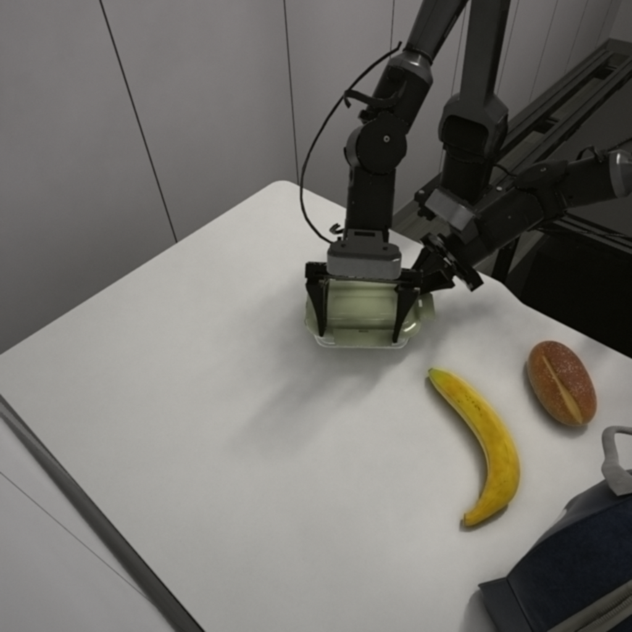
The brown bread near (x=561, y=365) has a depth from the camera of 61.9 centimeters.
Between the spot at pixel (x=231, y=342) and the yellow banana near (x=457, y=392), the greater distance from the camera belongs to the spot at pixel (x=231, y=342).
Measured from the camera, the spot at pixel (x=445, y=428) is 62.4 centimeters away.
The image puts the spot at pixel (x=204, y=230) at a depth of 90.4 centimeters.
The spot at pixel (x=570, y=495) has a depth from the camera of 56.2 centimeters.
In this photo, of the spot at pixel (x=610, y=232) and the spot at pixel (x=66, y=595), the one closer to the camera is the spot at pixel (x=66, y=595).
